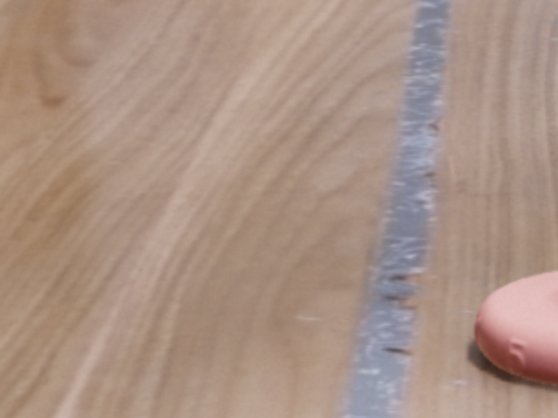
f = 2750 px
Depth estimate for the point at (259, 329), please. Reply in plain English.
=> I'd estimate 949 mm.
Depth estimate for the point at (186, 404), please. Reply in plain English.
=> I'd estimate 879 mm.
Depth estimate for the point at (48, 284), please. Reply in plain English.
=> I'd estimate 1012 mm.
